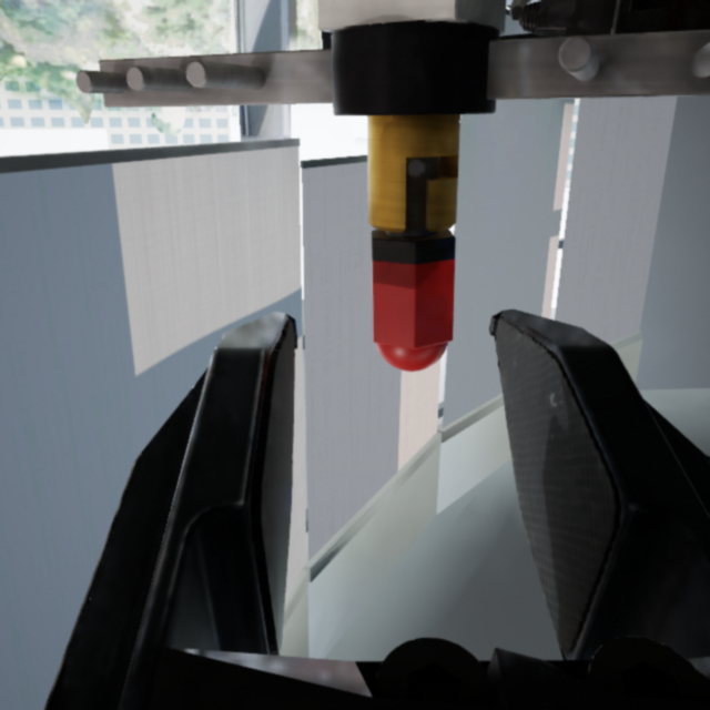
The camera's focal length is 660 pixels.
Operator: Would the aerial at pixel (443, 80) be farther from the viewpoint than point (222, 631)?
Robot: yep
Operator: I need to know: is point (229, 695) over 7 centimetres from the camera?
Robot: nope
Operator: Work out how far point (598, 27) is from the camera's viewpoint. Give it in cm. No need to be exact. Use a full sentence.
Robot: From the viewpoint of this photo, point (598, 27) is 23 centimetres away.
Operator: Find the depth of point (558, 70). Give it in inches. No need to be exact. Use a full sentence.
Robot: Looking through the camera, point (558, 70) is about 4 inches away.
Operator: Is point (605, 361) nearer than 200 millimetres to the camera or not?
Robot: yep
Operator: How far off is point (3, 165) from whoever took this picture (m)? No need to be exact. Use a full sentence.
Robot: The distance between the lens and point (3, 165) is 1.02 metres.
